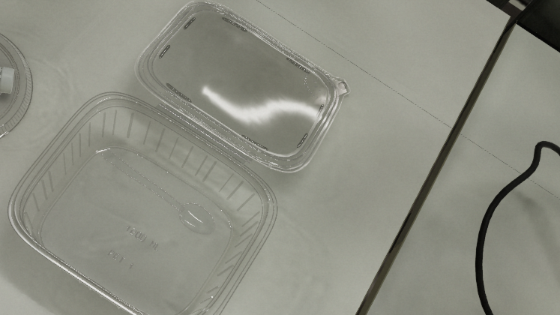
From the lens, the clear plastic container @ (x=275, y=117) is about eighty-three centimetres away.
The distance between the lens and the point at (x=390, y=54) is ninety-three centimetres.
From the lens, the point at (x=520, y=231) is about eighty-nine centimetres away.
The 3D distance between the point at (x=390, y=54) and the clear plastic container @ (x=275, y=117) comes to seventeen centimetres.
Along the camera's viewing axis, the point at (x=360, y=241) is eighty-three centimetres out.
In the real scene, the point at (x=404, y=30) and the point at (x=360, y=241) are separated by twenty-five centimetres, point to point.
